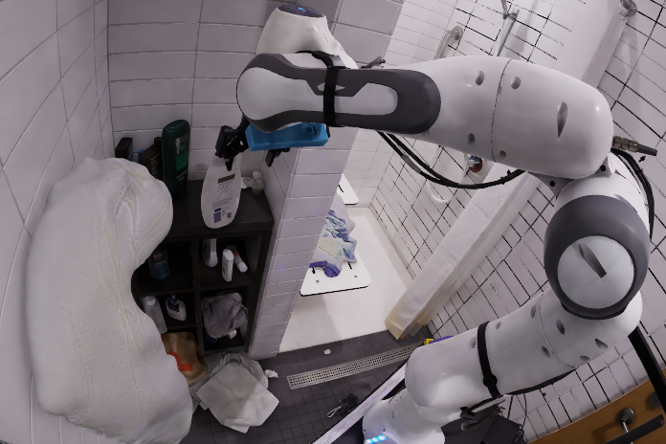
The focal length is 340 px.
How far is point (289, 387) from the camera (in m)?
1.536
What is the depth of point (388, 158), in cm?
219.0
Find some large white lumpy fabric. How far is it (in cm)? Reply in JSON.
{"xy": [93, 375], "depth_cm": 28.0}
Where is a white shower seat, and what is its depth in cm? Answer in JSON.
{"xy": [355, 280], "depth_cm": 146.0}
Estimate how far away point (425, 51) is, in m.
1.630
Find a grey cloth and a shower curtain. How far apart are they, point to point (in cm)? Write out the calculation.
Grey cloth: at (229, 311), depth ≈ 124.8 cm
Shower curtain: at (473, 224), depth ≈ 129.7 cm
Gap in the image plane ≈ 103.5 cm
Depth gap = 129.7 - 124.8 = 4.9 cm
Straight-line distance = sqrt(gap in the image plane^2 + depth gap^2) = sqrt(103.5^2 + 4.9^2) = 103.6 cm
